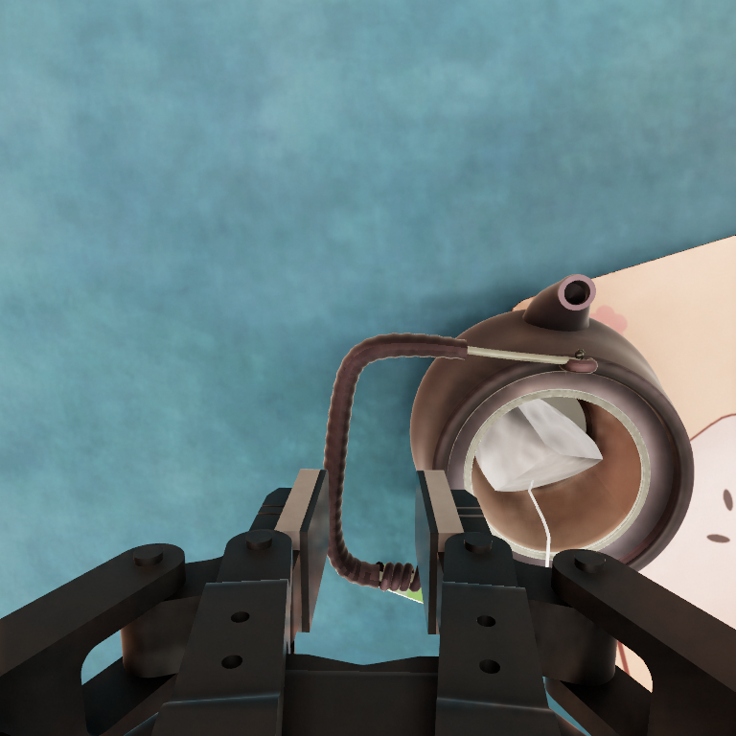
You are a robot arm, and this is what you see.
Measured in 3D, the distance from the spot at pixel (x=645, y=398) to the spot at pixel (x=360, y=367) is 85 millimetres.
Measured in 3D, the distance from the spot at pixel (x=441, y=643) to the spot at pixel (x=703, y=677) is 35 millimetres.
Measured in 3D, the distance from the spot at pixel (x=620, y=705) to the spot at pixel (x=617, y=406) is 105 millimetres.
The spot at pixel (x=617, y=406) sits 189 millimetres from the camera.
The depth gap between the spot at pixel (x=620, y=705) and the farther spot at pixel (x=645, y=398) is 83 millimetres.
